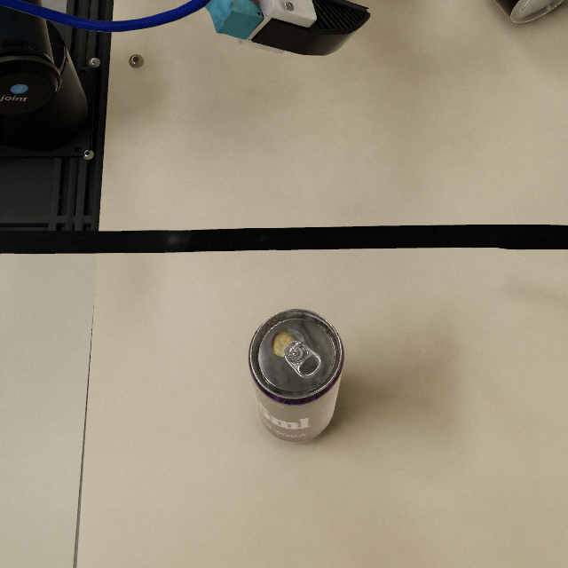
### please estimate depth for the purple can located at (306, 385)
Measure in centimeters. Number only.
57.0

### distance camera the surface at (162, 553)
Measure in centimeters. Number only.
68.9

### Estimate the camera's range to the surface at (514, 131). Measure in centimeters. Number only.
78.5

### Compute the depth of the surface at (524, 566) in camera coordinates. Measure in centimeters. Number only.
68.3

### Where along the depth axis is the surface at (301, 47), counting from the camera, in centimeters? Number only.
60.8

### Let me know the depth of the surface at (221, 306). Measure in centimeters. Number only.
74.3

